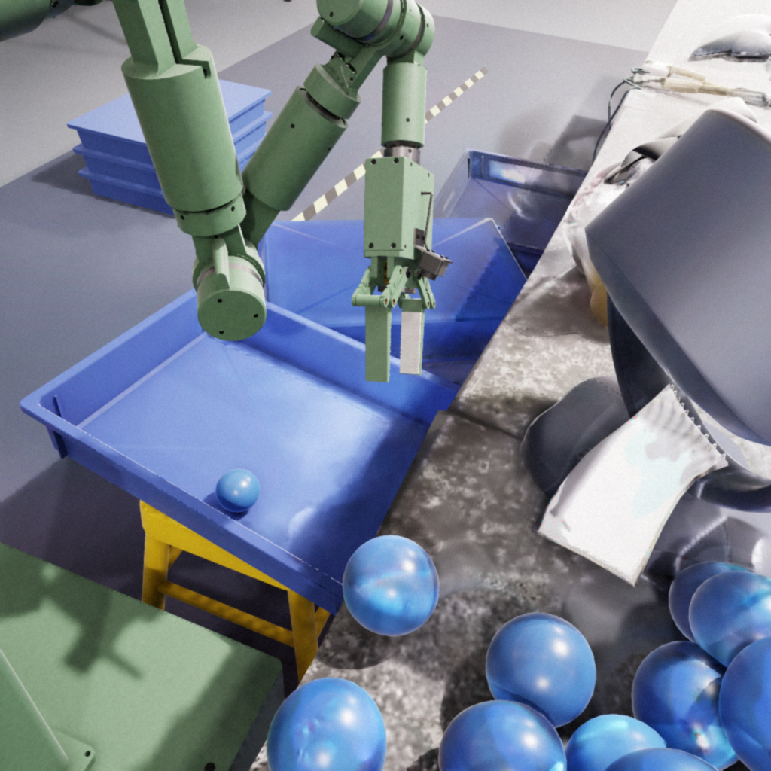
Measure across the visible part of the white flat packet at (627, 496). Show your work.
True span ≈ 13.2 cm
Endpoints: (583, 556), (688, 416)
Apparent span = √((688 - 583)² + (556 - 416)²) = 175 px
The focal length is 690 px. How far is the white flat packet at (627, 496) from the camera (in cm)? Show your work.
Depth = focal length × true span / apparent span = 690 × 13.2 / 175 = 52.0 cm
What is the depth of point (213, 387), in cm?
120.9
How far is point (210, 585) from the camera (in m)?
1.310
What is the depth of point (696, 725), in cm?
37.5
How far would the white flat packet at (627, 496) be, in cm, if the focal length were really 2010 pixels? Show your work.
Depth = focal length × true span / apparent span = 2010 × 13.2 / 175 = 151.6 cm
